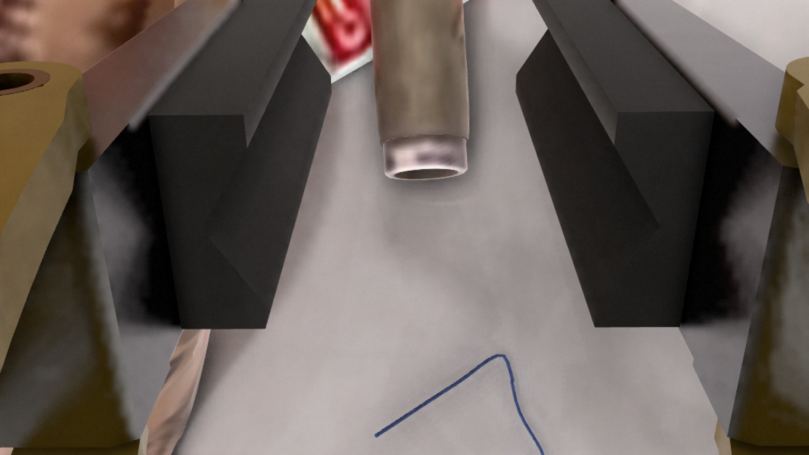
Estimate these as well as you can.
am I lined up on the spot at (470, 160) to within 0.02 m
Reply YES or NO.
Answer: NO
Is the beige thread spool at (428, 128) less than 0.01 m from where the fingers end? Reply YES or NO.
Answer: NO
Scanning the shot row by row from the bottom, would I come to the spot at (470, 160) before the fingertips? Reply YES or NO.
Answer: YES
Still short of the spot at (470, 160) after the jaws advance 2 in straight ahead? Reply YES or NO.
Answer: NO
